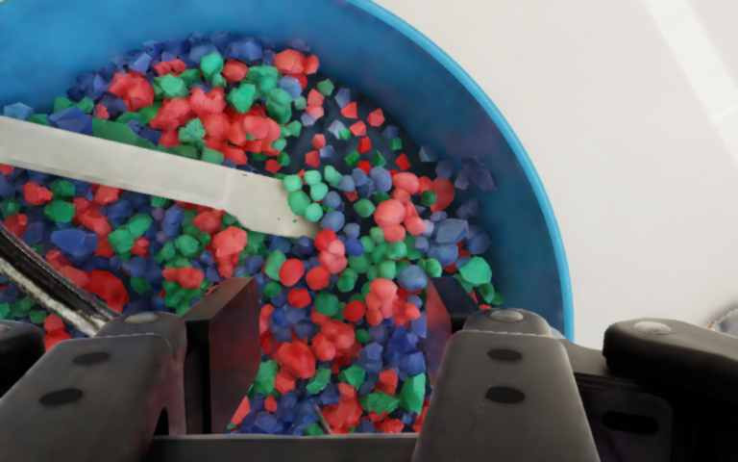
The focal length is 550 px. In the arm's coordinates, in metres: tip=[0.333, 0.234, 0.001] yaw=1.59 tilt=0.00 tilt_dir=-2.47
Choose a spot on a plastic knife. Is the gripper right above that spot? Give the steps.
Plastic knife: at (207, 179)
Going straight down, the gripper lands at: (346, 286)
Offset right in the image: about -0.035 m
Offset up in the image: about 0.032 m
Image right, in the arm's axes = (cos(yaw), sin(yaw)) = (cos(1.59), sin(1.59)) = (-0.019, 1.000)
Image up, in the arm's axes = (-sin(yaw), cos(yaw)) = (-1.000, -0.019)
Move = offset right * image right + offset up * image up = -0.035 * (-0.019, 1.000) + 0.032 * (-1.000, -0.019) = (-0.031, -0.036) m
New position = tip + move = (0.333, 0.234) + (-0.031, -0.036) = (0.302, 0.198) m
Distance to move = sqrt((-0.031)^2 + (-0.036)^2) = 0.048 m
Lined up (within 0.02 m)? 0.048 >= 0.02, so no
